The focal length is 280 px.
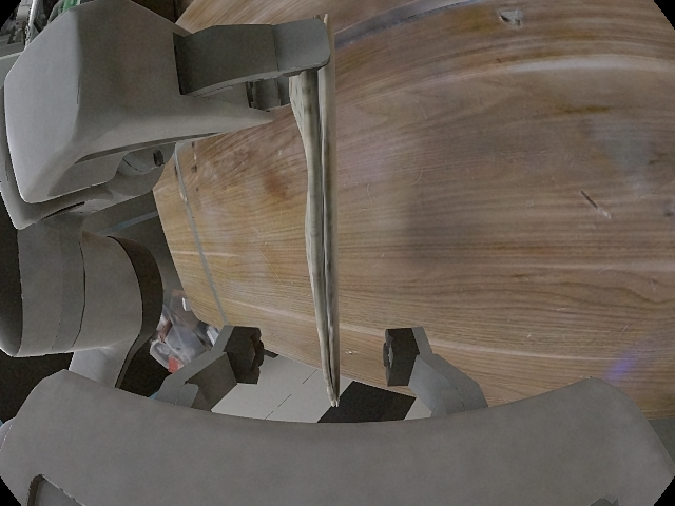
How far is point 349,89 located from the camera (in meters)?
0.25

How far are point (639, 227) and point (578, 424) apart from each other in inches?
8.98

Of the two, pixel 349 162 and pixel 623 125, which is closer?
pixel 623 125

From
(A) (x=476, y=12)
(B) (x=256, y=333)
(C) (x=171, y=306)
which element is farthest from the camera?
(C) (x=171, y=306)

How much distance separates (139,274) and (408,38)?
31.3 centimetres

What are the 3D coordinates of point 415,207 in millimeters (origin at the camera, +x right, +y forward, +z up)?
(76, 265, 45)

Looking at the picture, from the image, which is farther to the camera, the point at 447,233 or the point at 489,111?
the point at 447,233

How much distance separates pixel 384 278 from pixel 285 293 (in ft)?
0.61

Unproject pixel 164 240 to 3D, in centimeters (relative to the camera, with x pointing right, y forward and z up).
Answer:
(-119.6, 166.7, 8.4)

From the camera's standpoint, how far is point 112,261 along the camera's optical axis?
0.16 metres

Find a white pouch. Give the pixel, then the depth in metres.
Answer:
(319, 115), 0.094 metres

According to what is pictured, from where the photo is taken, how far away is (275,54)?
0.07 m

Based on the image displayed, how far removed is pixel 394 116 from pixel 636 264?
27.3 cm

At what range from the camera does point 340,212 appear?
0.32 meters

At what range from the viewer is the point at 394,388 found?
377mm

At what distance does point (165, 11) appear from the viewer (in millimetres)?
370

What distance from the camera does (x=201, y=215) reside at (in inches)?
20.20

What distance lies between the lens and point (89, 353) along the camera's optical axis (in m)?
0.18
